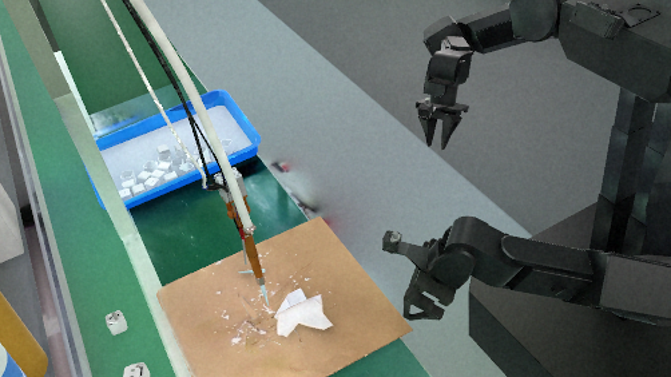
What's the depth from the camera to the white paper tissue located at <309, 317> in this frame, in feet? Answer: 4.1
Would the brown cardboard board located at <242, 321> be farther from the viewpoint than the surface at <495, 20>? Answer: No
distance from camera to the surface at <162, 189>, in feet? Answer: 5.2
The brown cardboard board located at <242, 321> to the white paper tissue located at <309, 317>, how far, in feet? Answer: 0.4
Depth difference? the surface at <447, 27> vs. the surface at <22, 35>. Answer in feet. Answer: 1.3
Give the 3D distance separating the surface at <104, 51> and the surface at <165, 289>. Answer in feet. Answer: 4.0
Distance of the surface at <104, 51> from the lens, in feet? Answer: 7.4
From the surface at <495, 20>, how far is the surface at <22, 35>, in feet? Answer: 3.2
